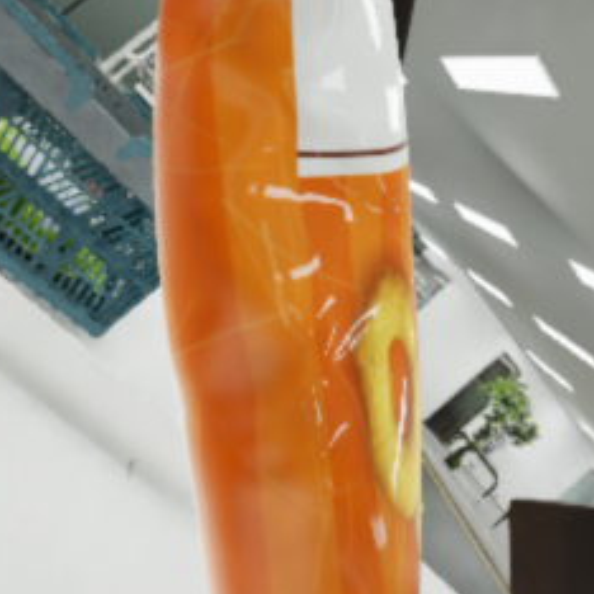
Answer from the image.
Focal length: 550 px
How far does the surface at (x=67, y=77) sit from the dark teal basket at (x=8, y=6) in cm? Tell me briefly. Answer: I get 5.9 centimeters.
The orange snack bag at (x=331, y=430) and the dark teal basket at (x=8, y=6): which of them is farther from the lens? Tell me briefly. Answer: The dark teal basket is more distant.
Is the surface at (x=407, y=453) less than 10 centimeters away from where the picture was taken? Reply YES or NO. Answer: YES.
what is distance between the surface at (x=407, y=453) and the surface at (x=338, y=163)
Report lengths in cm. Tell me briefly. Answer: Approximately 4.5 centimeters.
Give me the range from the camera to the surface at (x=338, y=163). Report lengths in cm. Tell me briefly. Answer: 7.0 centimeters from the camera.
